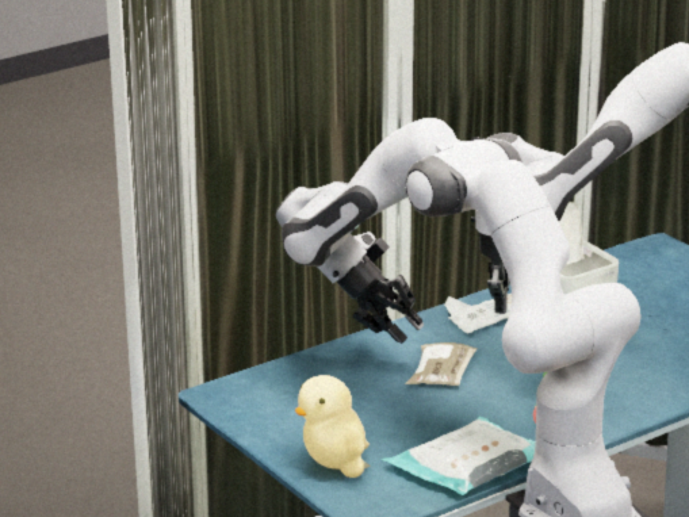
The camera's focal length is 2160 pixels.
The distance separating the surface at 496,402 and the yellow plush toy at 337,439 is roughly 0.40 m.
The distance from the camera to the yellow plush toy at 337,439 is 3.72 m.
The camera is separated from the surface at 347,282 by 4.03 m.
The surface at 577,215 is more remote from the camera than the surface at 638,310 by 0.65 m.
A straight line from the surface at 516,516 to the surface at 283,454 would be 0.43 m long.
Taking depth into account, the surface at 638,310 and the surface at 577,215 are 0.67 m apart.
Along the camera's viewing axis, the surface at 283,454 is 3.84 m out.
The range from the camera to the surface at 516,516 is 3.70 m.
